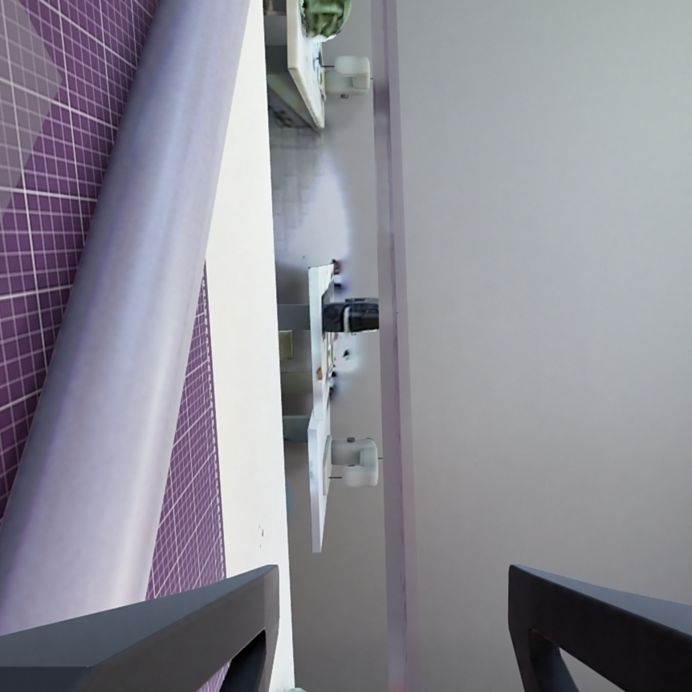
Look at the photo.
- How far does the camera sit from point column 154, row 231?
[A] 6 in
[B] 12 in
[C] 24 in
- B
- What's the camera's distance to point column 18, row 329?
[A] 6 in
[B] 10 in
[C] 4 in
- B
- whether point column 228, row 637 is farther from the viewer than point column 185, row 234
[A] Yes
[B] No
- B
- Camera distance of point column 199, row 202?
[A] 6 in
[B] 9 in
[C] 13 in
- C
- Distance of point column 205, row 240 from the lens?
[A] 25 in
[B] 13 in
[C] 7 in
- B
- Checking: how far is point column 107, row 42 from my camera right now?
[A] 22 in
[B] 14 in
[C] 9 in
- B
- Distance between point column 228, row 637 and point column 18, row 329 please
[A] 18 in
[B] 9 in
- B
